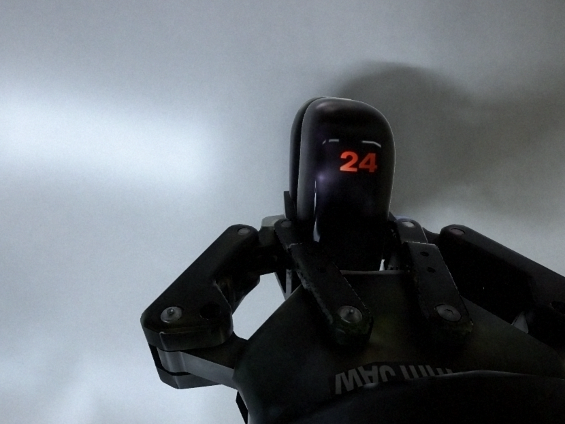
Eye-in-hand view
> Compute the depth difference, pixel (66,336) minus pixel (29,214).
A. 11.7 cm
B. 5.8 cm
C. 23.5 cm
B
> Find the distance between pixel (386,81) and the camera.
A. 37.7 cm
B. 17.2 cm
B
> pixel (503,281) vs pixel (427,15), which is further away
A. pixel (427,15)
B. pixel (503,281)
A
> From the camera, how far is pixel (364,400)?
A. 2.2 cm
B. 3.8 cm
B
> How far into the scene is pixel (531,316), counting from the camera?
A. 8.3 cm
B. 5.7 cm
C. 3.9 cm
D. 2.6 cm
A
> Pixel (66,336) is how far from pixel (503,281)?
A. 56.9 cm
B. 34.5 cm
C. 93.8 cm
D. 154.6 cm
B
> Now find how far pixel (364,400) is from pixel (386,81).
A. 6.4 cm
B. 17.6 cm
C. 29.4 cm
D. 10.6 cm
B
